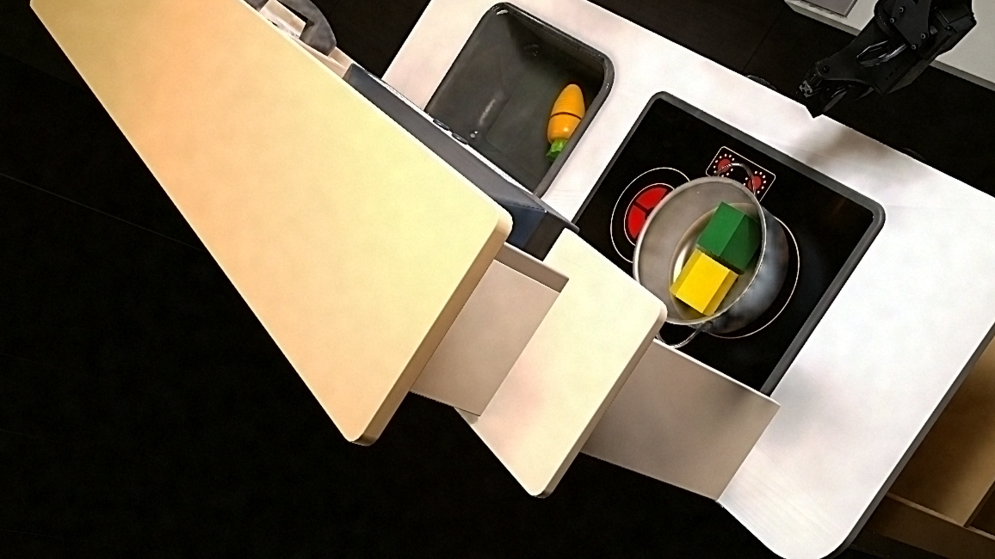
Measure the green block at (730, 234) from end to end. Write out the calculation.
True span ≈ 4.5 cm
Edge pixels: (709, 221), (756, 250)
Span in the image = √((756 − 709)² + (250 − 221)²) = 55 px
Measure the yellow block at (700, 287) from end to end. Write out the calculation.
True span ≈ 4.1 cm
Edge pixels: (689, 305), (717, 261)
Span in the image = √((717 − 689)² + (305 − 261)²) = 52 px
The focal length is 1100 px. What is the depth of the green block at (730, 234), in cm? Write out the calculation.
Distance = focal length × true span ÷ span in the image = 1100 × 4.5 ÷ 55 = 90.0 cm
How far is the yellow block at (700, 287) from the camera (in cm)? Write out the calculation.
Distance = focal length × true span ÷ span in the image = 1100 × 4.1 ÷ 52 = 86.7 cm
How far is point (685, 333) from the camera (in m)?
0.90
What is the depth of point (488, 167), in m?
0.69
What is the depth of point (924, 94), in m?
1.48
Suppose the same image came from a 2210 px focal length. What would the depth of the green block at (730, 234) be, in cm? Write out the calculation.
Distance = focal length × true span ÷ span in the image = 2210 × 4.5 ÷ 55 = 180.8 cm
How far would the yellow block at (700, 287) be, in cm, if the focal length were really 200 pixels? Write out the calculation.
Distance = focal length × true span ÷ span in the image = 200 × 4.1 ÷ 52 = 15.8 cm
